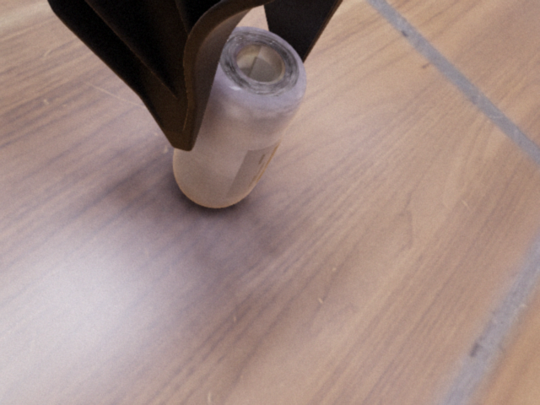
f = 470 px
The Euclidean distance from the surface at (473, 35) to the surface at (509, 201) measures 0.172 m.
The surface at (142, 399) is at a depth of 0.225 m.
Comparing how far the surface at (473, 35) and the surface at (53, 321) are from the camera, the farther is the surface at (473, 35).
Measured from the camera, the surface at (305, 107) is 0.335 m away.
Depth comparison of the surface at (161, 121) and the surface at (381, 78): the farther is the surface at (381, 78).
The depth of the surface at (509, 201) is 0.358 m.
